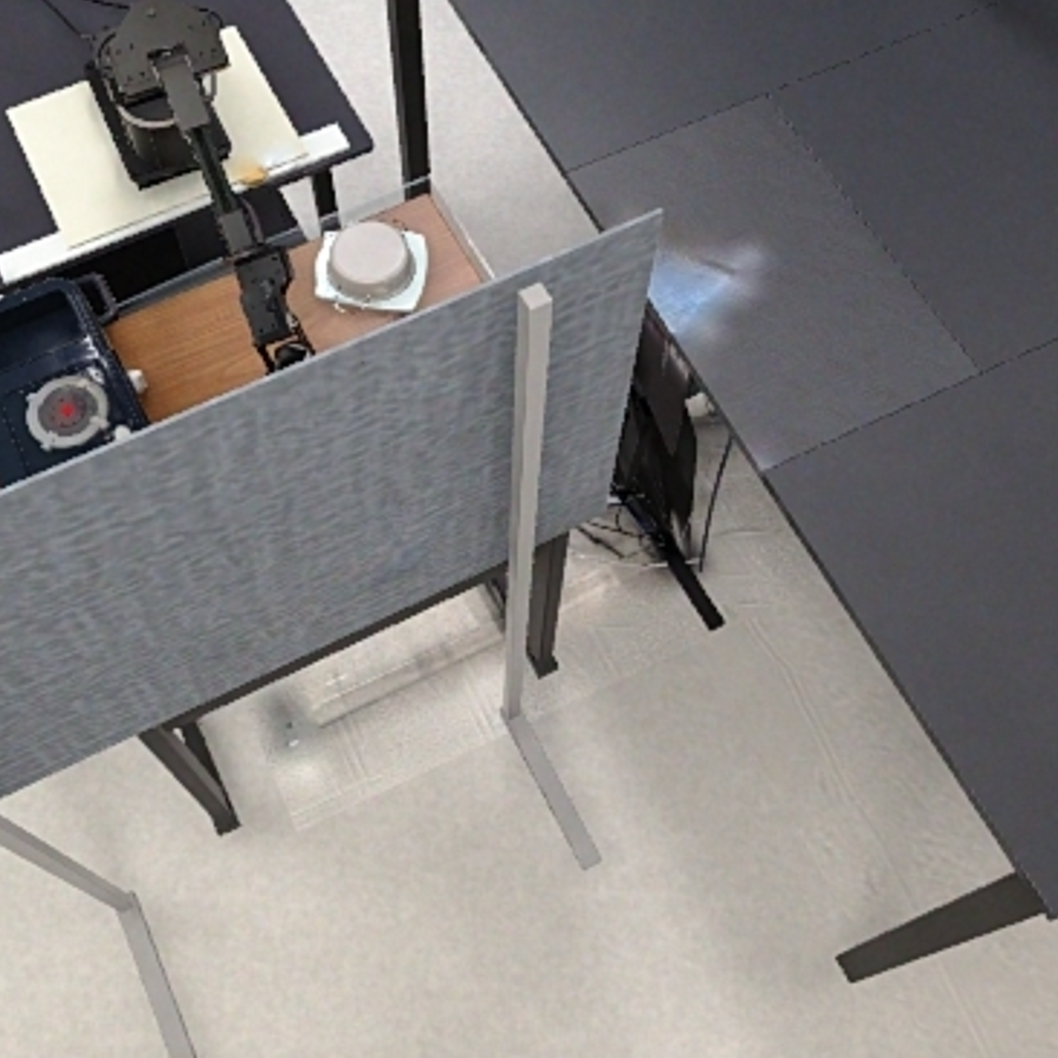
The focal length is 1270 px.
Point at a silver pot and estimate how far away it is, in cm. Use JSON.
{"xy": [365, 270], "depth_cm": 138.0}
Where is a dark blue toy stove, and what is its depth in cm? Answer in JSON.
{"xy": [50, 357], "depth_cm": 133.6}
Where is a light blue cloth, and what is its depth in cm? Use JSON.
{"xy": [411, 296], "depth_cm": 140.1}
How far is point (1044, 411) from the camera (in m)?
1.275
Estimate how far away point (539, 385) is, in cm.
102.8
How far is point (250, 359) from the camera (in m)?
1.382
